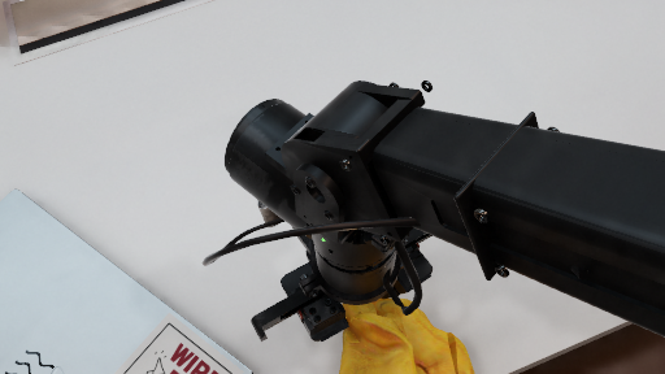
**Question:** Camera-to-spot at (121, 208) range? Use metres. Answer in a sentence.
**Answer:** The spot at (121, 208) sits 0.645 m from the camera.

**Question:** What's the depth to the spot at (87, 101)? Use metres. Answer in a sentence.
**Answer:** The spot at (87, 101) lies at roughly 0.719 m from the camera.

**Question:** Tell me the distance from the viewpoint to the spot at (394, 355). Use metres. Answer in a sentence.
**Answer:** The distance between the lens and the spot at (394, 355) is 0.496 m.

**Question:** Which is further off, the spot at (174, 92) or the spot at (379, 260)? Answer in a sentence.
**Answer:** Of the pair the spot at (174, 92) and the spot at (379, 260), the one farther out is the spot at (174, 92).

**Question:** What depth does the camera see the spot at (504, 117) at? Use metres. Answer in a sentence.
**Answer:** The range from the camera to the spot at (504, 117) is 0.674 m.

